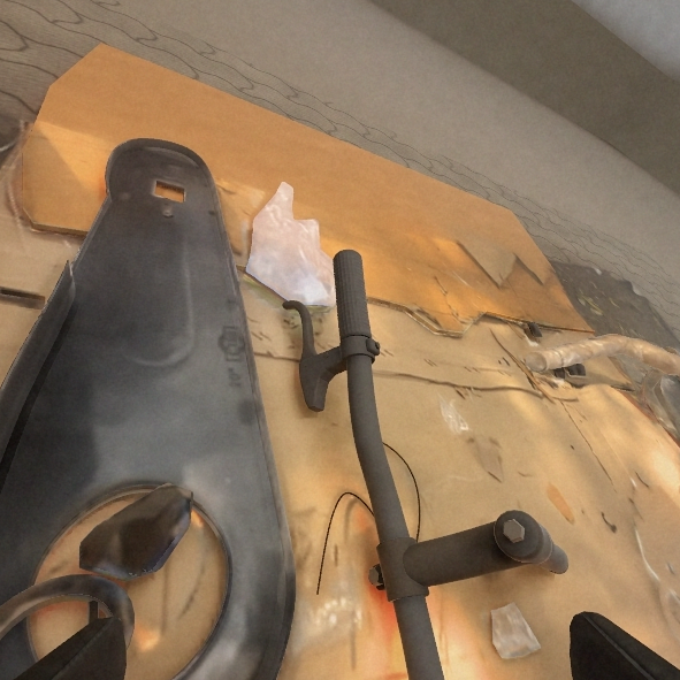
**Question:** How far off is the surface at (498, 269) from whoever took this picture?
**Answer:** 89.7 cm

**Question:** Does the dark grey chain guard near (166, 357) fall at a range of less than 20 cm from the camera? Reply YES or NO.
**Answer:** NO

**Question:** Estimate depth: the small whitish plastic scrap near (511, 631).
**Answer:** 35.3 cm

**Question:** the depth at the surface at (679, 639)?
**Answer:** 44.6 cm

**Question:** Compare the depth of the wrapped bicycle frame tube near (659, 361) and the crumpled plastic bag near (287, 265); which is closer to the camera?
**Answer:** the crumpled plastic bag

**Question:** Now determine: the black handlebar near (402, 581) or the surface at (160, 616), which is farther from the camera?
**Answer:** the black handlebar near (402, 581)

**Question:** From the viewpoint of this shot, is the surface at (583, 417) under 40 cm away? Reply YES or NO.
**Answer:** NO

